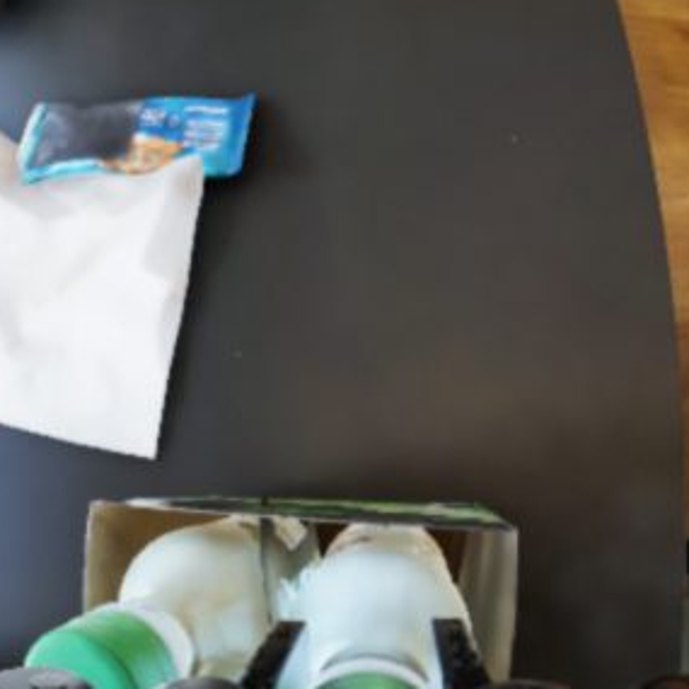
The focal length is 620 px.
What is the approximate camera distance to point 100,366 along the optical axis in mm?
273

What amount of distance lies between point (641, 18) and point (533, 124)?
114.7cm

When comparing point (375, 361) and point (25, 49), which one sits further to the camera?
point (25, 49)

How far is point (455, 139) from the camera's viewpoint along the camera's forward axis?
281 mm

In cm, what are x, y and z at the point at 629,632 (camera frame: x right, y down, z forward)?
(12.4, 12.7, 23.1)

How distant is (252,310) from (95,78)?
0.171 m

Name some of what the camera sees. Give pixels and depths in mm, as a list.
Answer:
- blue snack bar package (66, 143): 288 mm
- white rectangular sheet (93, 332): 277 mm

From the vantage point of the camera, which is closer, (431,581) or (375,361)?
(431,581)

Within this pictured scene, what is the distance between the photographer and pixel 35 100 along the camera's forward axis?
0.310 meters

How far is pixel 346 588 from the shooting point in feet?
0.442

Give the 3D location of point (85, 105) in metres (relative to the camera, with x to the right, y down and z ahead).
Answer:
(-0.139, -0.127, 0.294)

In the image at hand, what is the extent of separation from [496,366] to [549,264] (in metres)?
0.053

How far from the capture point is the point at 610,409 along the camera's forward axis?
0.822ft

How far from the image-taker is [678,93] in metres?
1.054

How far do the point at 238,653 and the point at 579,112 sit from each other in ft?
0.912

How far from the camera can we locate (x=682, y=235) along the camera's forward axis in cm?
99.9

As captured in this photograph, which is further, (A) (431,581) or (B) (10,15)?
(B) (10,15)

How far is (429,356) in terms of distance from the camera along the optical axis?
0.860 feet
